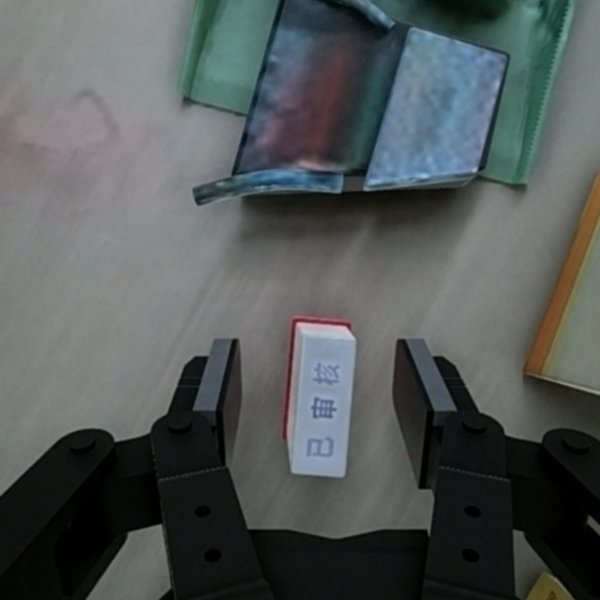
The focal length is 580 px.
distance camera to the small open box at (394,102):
17.1 cm
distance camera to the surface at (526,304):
20.3 cm
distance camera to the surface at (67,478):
10.6 cm
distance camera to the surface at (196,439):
11.6 cm
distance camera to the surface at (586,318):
17.3 cm
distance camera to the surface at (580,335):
17.3 cm
